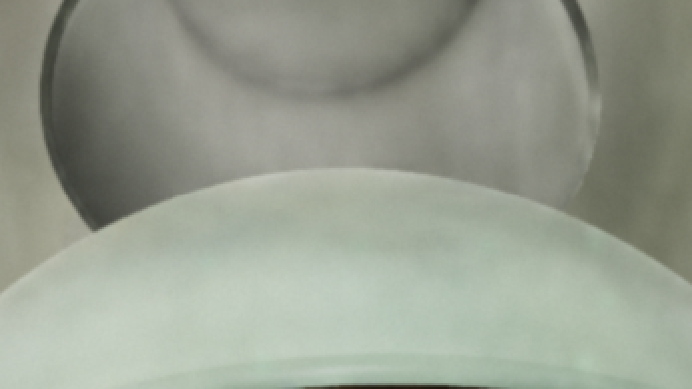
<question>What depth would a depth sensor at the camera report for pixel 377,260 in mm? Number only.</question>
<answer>77</answer>
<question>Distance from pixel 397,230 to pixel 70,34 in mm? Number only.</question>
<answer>115</answer>
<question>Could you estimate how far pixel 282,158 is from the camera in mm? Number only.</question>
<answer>253</answer>
